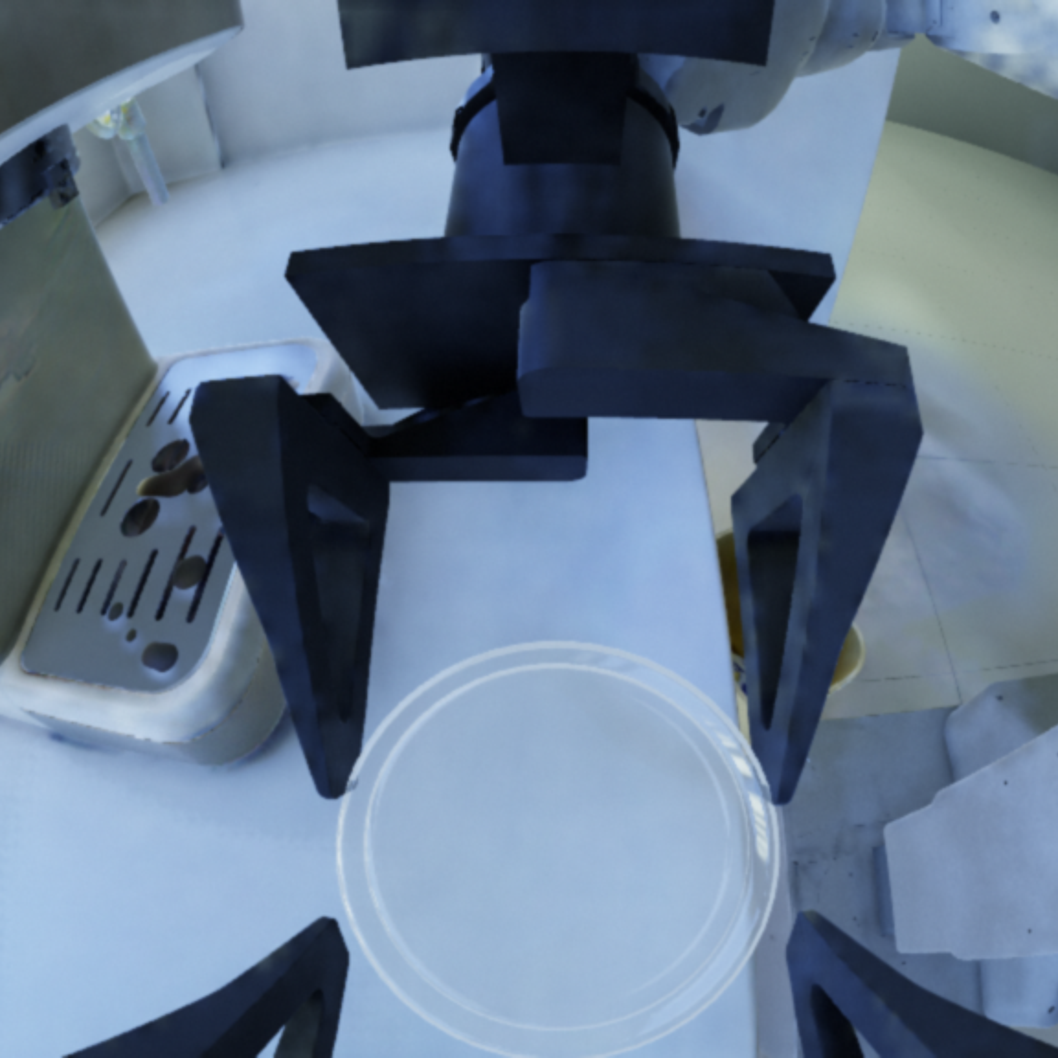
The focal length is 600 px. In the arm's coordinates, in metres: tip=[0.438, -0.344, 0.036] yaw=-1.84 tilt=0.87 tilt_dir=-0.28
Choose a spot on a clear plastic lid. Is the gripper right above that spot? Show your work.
Clear plastic lid: at (513, 785)
Spot straight below the gripper: (567, 939)
Offset right in the image ≈ -0.010 m
Offset up in the image ≈ 0.033 m
Image right, in the arm's axes = (cos(yaw), sin(yaw)) = (cos(-1.84), sin(-1.84)) = (-0.266, -0.964)
Image up, in the arm's axes = (-sin(yaw), cos(yaw)) = (0.964, -0.266)
Move = offset right · image right + offset up · image up = -0.010 · (-0.266, -0.964) + 0.033 · (0.964, -0.266) = (0.034, 0.001) m
New position = tip + move = (0.438, -0.344) + (0.034, 0.001) = (0.472, -0.343) m
Distance to move = √(0.034² + 0.001²) = 0.034 m
Lined up (within 0.02 m)? 0.034 ≥ 0.02, so no
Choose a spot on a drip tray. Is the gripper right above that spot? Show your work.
Drip tray: at (129, 645)
Spot straight below the gripper: (567, 939)
Offset right in the image ≈ -0.143 m
Offset up in the image ≈ 0.071 m
Image right, in the arm's axes = (cos(yaw), sin(yaw)) = (cos(-1.84), sin(-1.84)) = (-0.266, -0.964)
Image up, in the arm's axes = (-sin(yaw), cos(yaw)) = (0.964, -0.266)
Move = offset right · image right + offset up · image up = -0.143 · (-0.266, -0.964) + 0.071 · (0.964, -0.266) = (0.106, 0.119) m
New position = tip + move = (0.438, -0.344) + (0.106, 0.119) = (0.544, -0.225) m
Distance to move = √(0.106² + 0.119²) = 0.159 m
Lined up (within 0.02 m)? 0.159 ≥ 0.02, so no
